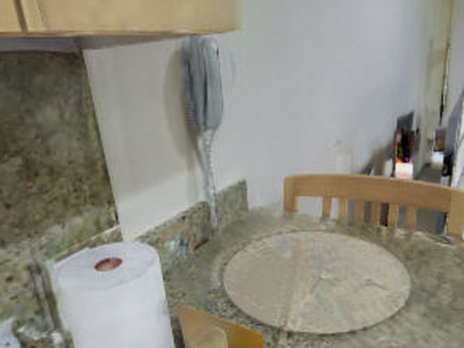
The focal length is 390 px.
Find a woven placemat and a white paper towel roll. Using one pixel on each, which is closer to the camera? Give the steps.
Woven placemat: at (330, 272), depth ≈ 79.3 cm
White paper towel roll: at (91, 297), depth ≈ 51.2 cm
Compare the depths: 51.2 < 79.3
Answer: white paper towel roll
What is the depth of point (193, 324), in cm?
59.1
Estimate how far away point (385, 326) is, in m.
0.639
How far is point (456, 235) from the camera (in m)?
0.938
